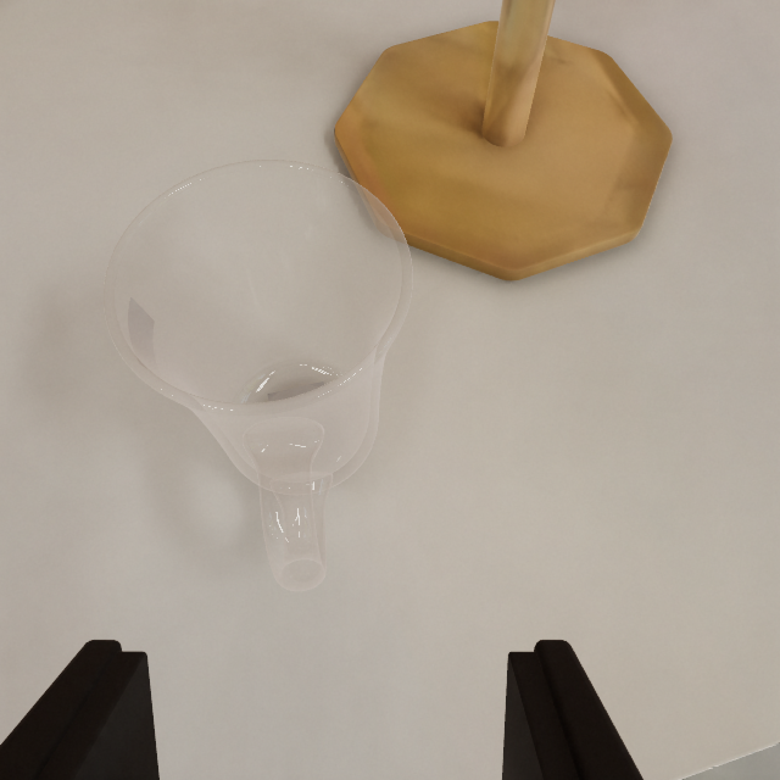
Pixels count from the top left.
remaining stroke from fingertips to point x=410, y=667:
13.5 cm.
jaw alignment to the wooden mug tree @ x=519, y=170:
6.9 cm right / 8.3 cm up.
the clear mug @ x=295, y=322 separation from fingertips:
18.6 cm.
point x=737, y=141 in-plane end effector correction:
18.4 cm right / 9.9 cm up.
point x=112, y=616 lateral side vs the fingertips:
Left.
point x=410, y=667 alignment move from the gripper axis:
1.4 cm right / 9.0 cm down.
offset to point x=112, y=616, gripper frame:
9.1 cm left / 7.7 cm down / 14.5 cm forward.
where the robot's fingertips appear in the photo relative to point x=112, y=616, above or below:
Below.
